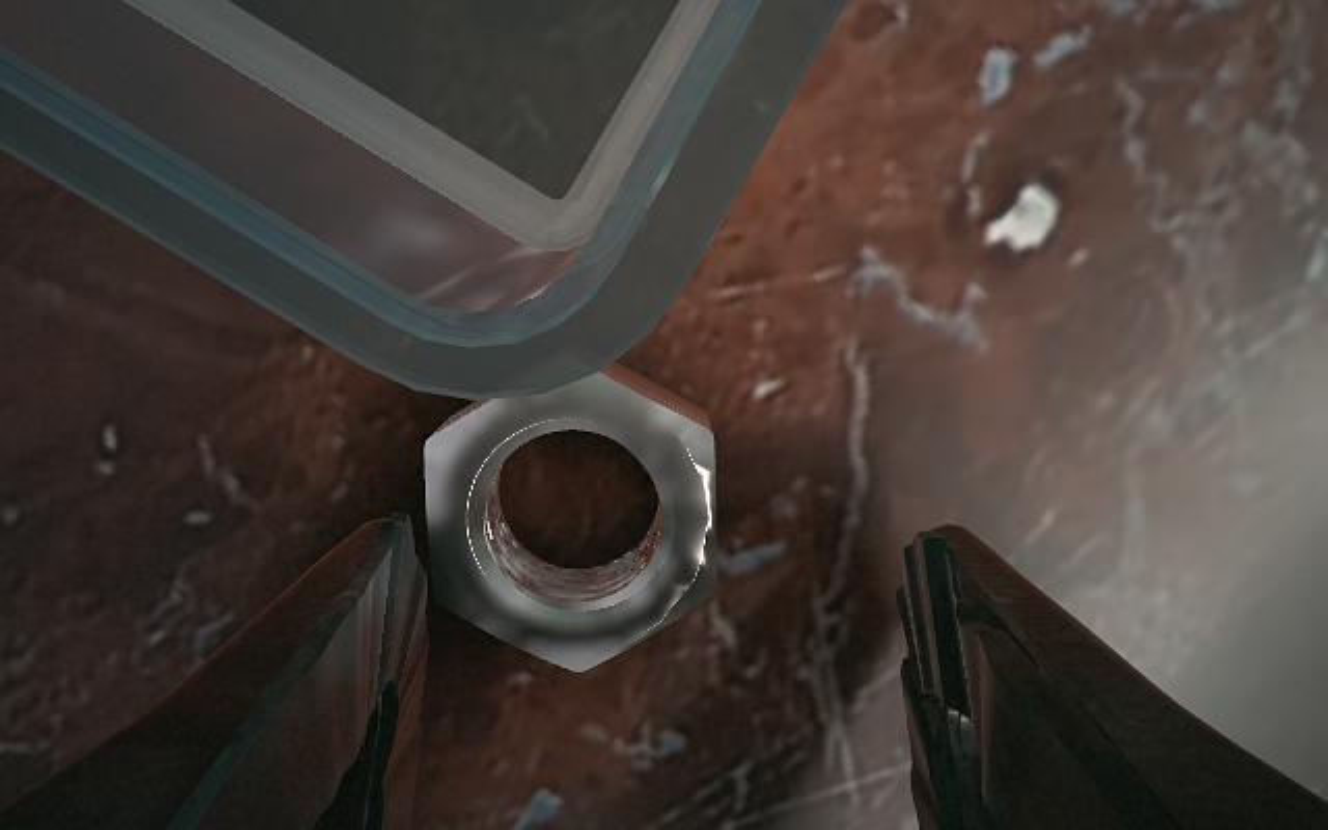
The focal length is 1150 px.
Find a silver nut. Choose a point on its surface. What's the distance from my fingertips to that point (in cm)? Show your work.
Where the fingertips would meet: at (673, 591), depth ≈ 9.9 cm
Silver nut: at (594, 613), depth ≈ 9.4 cm
Forward = object depth − fingertip depth = 9.4 − 9.9 = -0.5 cm
Right of the fingertips ≈ -0.7 cm
Down from the fingertips ≈ 0.1 cm
Distance = √(forward² + right² + down²) = √((-0.5)² + (-0.7)² + 0.1²) = 0.9 cm
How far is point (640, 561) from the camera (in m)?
0.10
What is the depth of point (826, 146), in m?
0.10
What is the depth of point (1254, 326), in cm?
10.4
